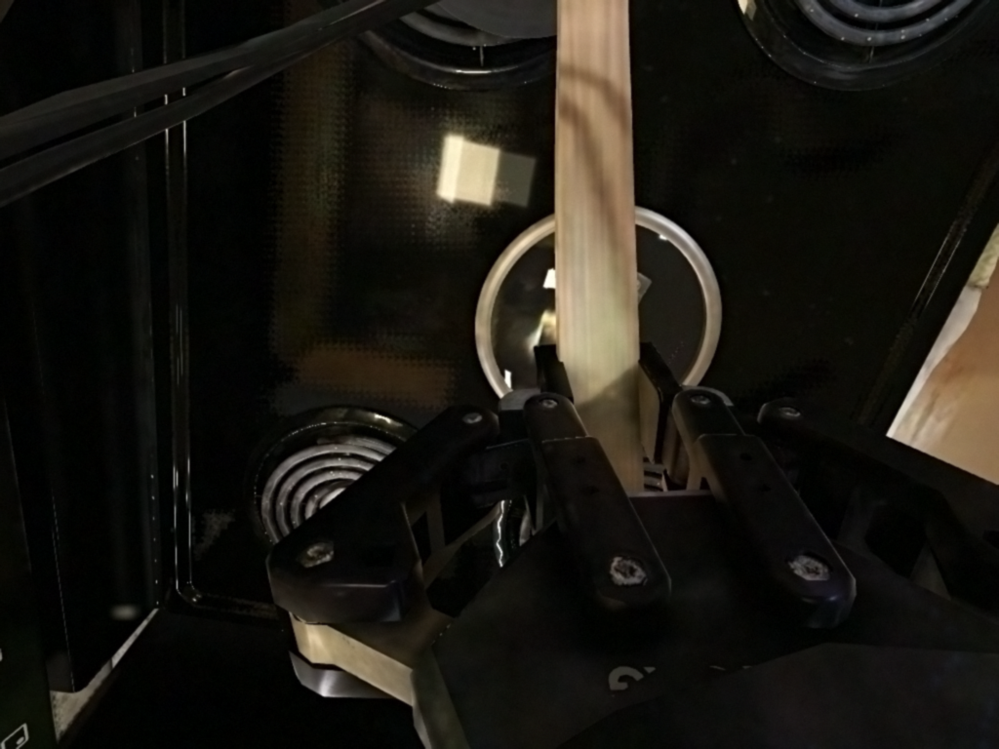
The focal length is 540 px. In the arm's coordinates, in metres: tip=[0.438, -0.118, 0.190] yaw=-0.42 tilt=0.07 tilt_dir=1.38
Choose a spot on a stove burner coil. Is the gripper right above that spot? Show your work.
Stove burner coil: at (814, 13)
Spot straight below the gripper: (543, 262)
Gap right in the picture ≈ 0.155 m
Gap up in the picture ≈ 0.143 m
Picture right, in the arm's axes = (cos(yaw), sin(yaw)) = (cos(-0.42), sin(-0.42)) = (0.913, -0.408)
Picture up, in the arm's axes = (-sin(yaw), cos(yaw)) = (0.408, 0.913)
Move = gap right × picture right + gap up × picture up = 0.155 × (0.913, -0.408) + 0.143 × (0.408, 0.913) = (0.200, 0.067) m
Target = tip + move = (0.438, -0.118) + (0.200, 0.067) = (0.638, -0.051) m
Distance to move = √(0.200² + 0.067²) = 0.211 m
Lined up (within 0.02 m)? 0.211 ≥ 0.02, so no
